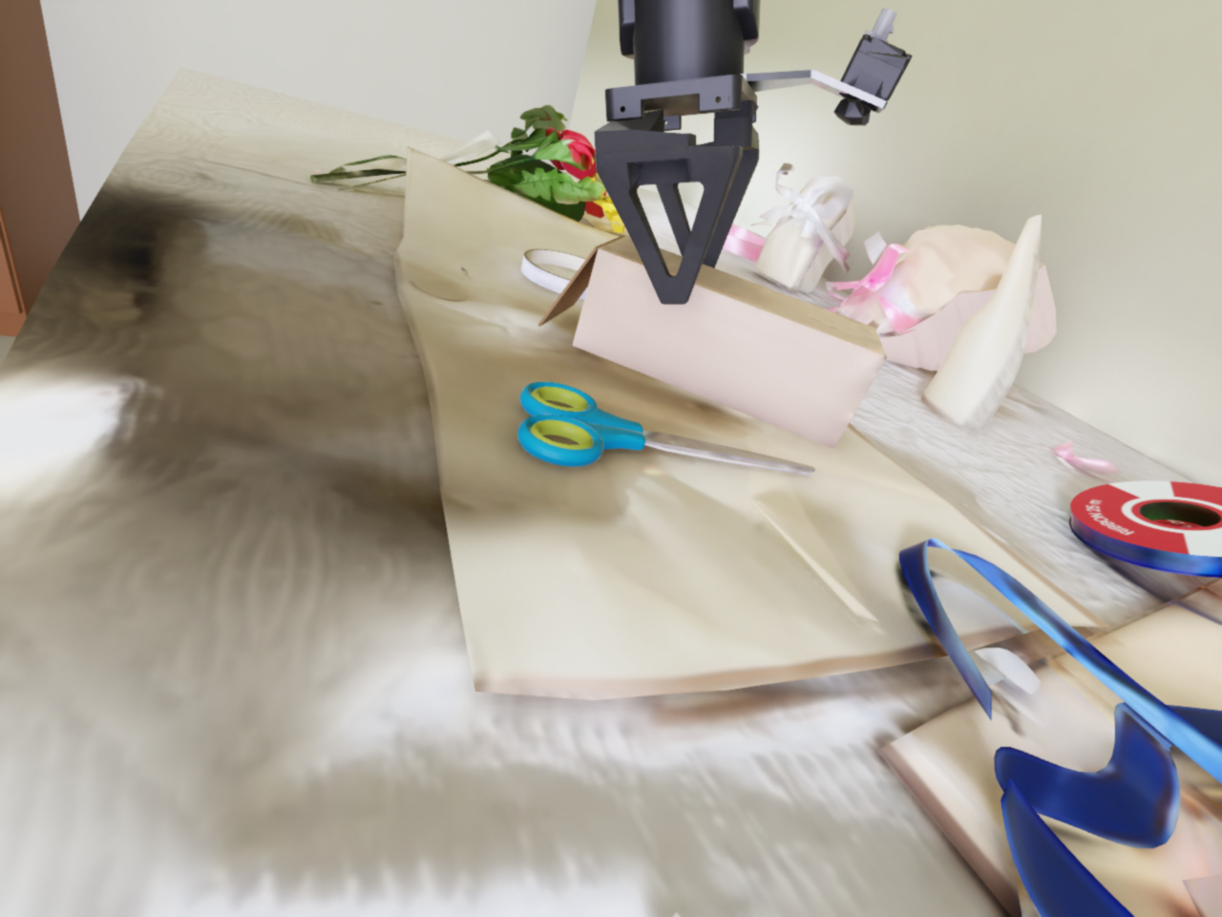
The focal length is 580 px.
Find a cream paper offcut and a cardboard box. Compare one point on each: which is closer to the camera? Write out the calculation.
Cream paper offcut: at (777, 525), depth ≈ 25.2 cm
Cardboard box: at (798, 362), depth ≈ 32.9 cm
Compare the depths: 25.2 < 32.9
Closer: cream paper offcut
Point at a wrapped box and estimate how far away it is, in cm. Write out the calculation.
Pixel: (794, 239)
Edges: (789, 288), (818, 176)
Size in pixels = sqrt((818 - 789)^2 + (288 - 176)^2) = 116 px
True size ≈ 13.5 cm
Depth = focal length * true size / size in pixels = 580 * 13.5 / 116 = 67.5 cm
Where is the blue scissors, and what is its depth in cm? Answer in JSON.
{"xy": [587, 428], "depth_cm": 26.7}
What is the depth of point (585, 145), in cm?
60.9
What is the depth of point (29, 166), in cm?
136.8
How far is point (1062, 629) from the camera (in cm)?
22.3
